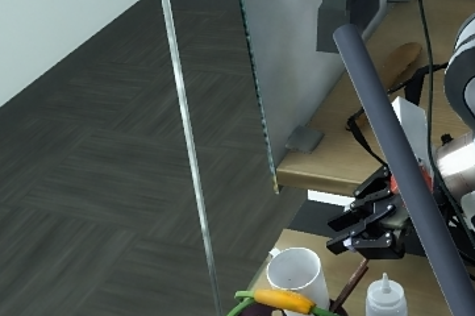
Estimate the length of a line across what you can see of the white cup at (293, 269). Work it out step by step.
Actual size ≈ 8.0 cm
Endpoints: (270, 260), (326, 283)
Size in the image = sqrt((326 - 270)^2 + (283 - 260)^2) = 61 px
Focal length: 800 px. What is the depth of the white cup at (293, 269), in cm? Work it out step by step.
Depth = focal length * actual size / size in the image = 800 * 8.0 / 61 = 104.9 cm
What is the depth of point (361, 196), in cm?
102.0
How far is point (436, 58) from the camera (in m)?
1.368
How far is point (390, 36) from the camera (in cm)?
146.8
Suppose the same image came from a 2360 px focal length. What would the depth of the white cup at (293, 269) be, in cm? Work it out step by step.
Depth = focal length * actual size / size in the image = 2360 * 8.0 / 61 = 309.5 cm
